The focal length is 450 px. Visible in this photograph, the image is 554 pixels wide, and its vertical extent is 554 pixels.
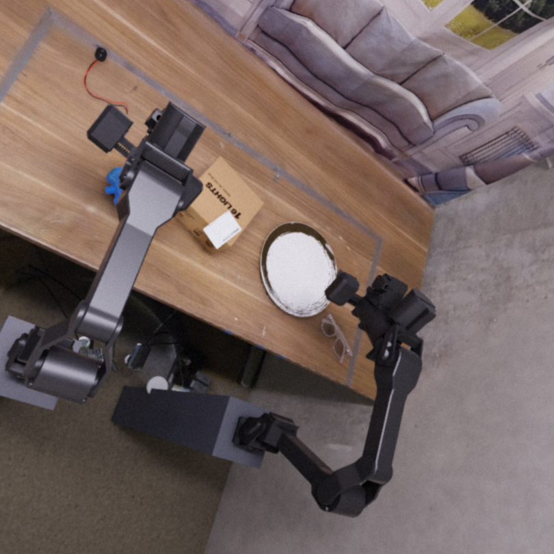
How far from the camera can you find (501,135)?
4.223 ft

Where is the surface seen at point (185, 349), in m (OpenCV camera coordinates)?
(-0.391, 0.308, 1.910)

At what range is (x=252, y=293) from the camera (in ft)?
3.792

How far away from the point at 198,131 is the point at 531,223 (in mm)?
1105

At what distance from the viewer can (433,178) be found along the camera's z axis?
150.3cm

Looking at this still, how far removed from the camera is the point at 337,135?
143.1 cm

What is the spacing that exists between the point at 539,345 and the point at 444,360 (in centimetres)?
26.9

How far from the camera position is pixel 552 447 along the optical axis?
3.298 ft

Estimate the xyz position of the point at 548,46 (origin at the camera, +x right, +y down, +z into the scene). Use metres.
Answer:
(0.610, -0.515, 1.060)

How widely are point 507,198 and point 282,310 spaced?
824 millimetres

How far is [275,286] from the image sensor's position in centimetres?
119.5

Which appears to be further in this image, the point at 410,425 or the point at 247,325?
the point at 410,425

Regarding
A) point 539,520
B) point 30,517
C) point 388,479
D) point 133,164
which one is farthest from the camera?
point 30,517

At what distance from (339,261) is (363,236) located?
138mm

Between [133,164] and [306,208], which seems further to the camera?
[306,208]

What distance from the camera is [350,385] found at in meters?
1.293

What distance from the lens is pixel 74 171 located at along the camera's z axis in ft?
3.139
